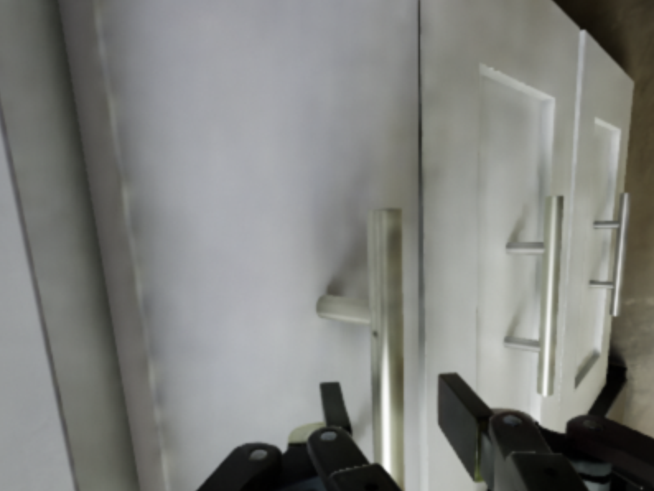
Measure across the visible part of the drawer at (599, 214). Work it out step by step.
Physical size: about 44.8 cm
Edge pixels: (588, 410), (608, 54)
Apparent size = sqrt((608 - 588)^2 + (410 - 54)^2) = 357 px
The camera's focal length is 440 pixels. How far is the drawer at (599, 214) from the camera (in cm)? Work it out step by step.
Depth = focal length * physical size / apparent size = 440 * 44.8 / 357 = 55.2 cm
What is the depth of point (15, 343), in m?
0.086
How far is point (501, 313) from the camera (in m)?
0.349
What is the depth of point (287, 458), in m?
0.118
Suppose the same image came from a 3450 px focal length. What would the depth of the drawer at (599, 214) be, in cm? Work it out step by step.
Depth = focal length * physical size / apparent size = 3450 * 44.8 / 357 = 432.9 cm
